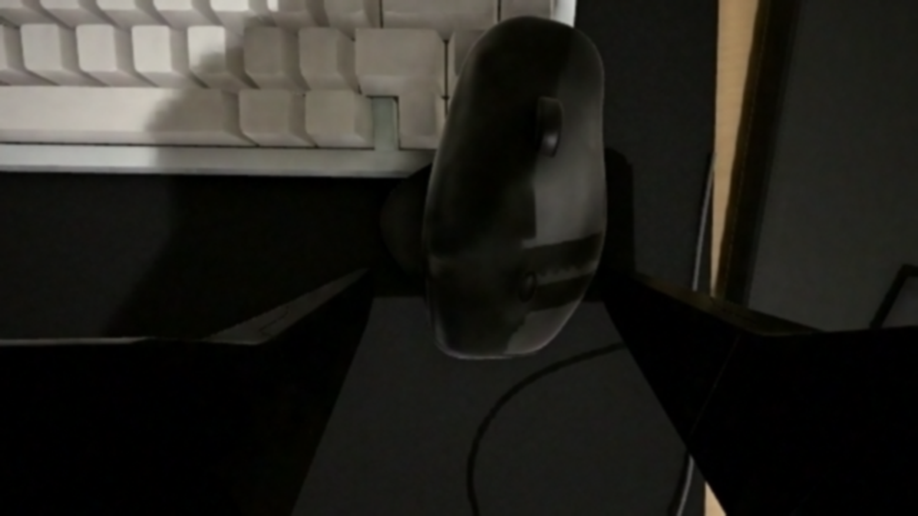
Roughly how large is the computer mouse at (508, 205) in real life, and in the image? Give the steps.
True span ~ 10.5 cm
Opposite edges: (433, 340), (596, 47)
Span in the image = sqrt((596 - 433)**2 + (340 - 47)**2) = 335 px
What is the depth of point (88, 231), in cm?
13.9
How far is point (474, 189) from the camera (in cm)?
7.6
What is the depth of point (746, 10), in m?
0.130
